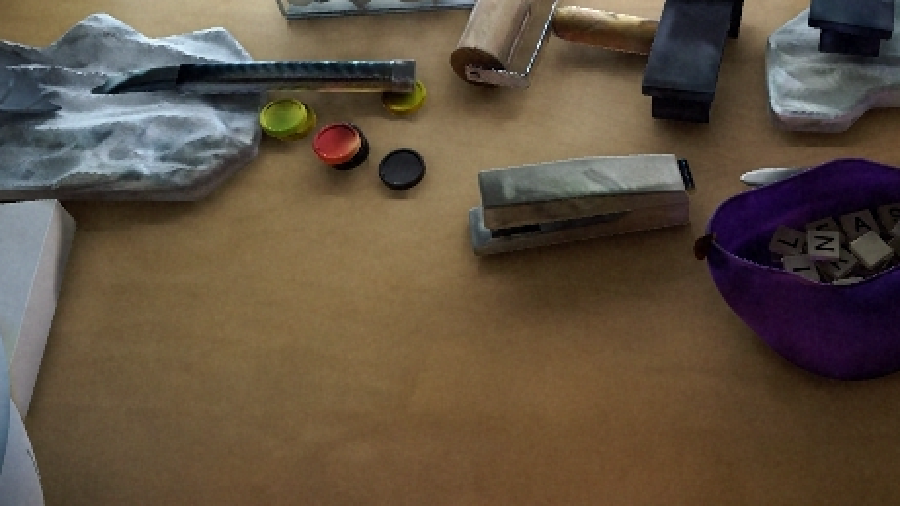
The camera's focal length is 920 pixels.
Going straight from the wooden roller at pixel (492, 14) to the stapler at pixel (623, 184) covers seventeen centimetres.
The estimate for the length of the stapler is fourteen centimetres.
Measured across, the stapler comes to five centimetres.
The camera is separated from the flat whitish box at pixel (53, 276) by fifty-seven centimetres.
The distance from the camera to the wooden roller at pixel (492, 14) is sixty-five centimetres.
